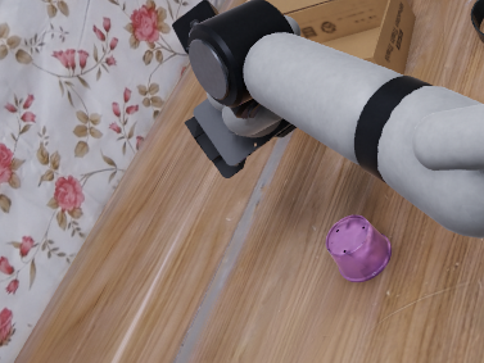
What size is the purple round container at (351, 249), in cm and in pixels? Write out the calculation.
Actual size ≈ 6.8 cm
Opposite edges: (333, 225), (381, 273)
Apparent size = √((381 - 333)² + (273 - 225)²) = 68 px
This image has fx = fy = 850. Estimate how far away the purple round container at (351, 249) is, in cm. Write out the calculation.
Depth = focal length × actual size / apparent size = 850 × 6.8 / 68 = 85.0 cm
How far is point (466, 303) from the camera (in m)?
0.78
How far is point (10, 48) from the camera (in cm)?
107.4
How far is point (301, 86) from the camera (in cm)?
52.7
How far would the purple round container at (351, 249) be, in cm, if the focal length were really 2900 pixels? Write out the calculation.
Depth = focal length × actual size / apparent size = 2900 × 6.8 / 68 = 290.0 cm
